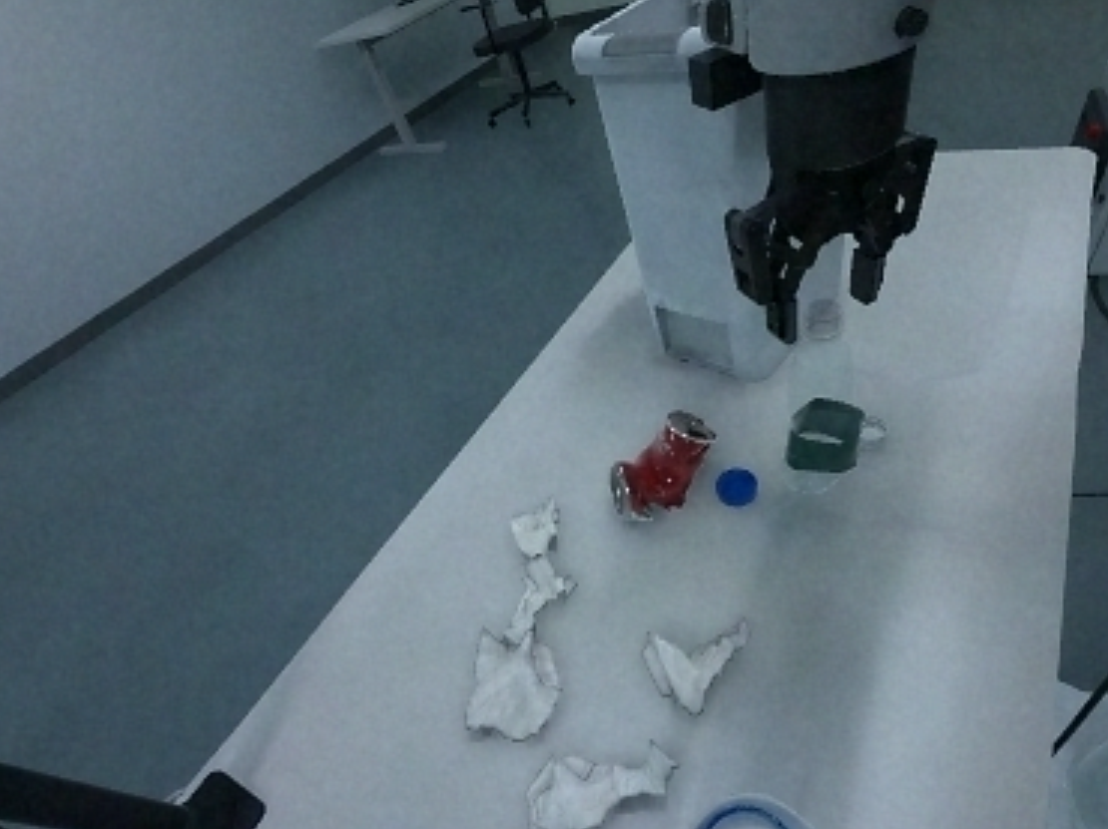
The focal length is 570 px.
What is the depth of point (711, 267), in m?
0.56
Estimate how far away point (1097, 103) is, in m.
1.56
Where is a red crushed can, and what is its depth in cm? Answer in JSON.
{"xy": [660, 474], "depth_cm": 55.8}
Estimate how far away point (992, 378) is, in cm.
57.1
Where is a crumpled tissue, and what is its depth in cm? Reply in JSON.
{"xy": [573, 803], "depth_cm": 39.4}
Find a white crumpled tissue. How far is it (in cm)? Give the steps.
Pixel: (510, 707)
Opposite edges: (476, 677), (559, 692)
Size in the image = sqrt((559 - 476)^2 + (692 - 677)^2) = 84 px
Real size: about 7.2 cm
Depth = focal length * real size / size in the image = 570 * 7.2 / 84 = 48.9 cm
